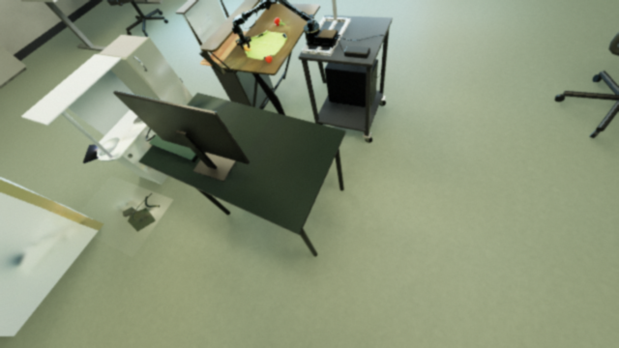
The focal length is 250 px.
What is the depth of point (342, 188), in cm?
185.0
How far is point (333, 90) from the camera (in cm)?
203.6
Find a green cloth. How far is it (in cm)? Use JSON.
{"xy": [263, 40], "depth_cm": 178.7}
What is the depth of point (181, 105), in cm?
95.7
